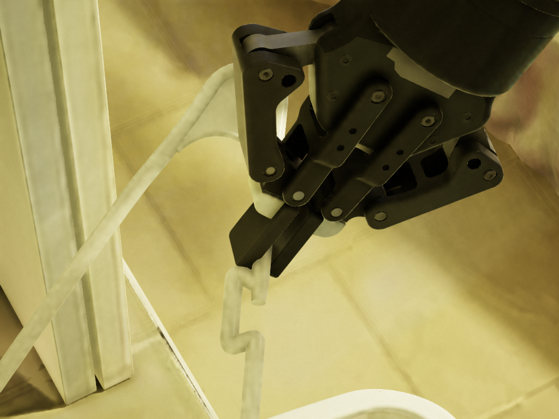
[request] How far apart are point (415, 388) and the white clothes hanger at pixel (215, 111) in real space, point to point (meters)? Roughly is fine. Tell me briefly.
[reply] I'd say 1.5 meters.
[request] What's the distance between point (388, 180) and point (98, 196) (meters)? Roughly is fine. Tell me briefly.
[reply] My estimate is 0.8 meters.
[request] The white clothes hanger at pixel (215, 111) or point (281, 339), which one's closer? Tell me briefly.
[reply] The white clothes hanger at pixel (215, 111), by the look of it.
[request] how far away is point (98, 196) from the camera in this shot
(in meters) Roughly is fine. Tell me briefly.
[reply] I'd estimate 1.4 meters.
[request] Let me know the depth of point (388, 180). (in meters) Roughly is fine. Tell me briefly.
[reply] 0.7 meters.
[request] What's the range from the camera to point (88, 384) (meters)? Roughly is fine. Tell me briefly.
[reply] The camera is 1.7 meters from point (88, 384).
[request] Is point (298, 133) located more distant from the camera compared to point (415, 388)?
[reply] No.
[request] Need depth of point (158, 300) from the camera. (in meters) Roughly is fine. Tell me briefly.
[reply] Around 2.2 meters.
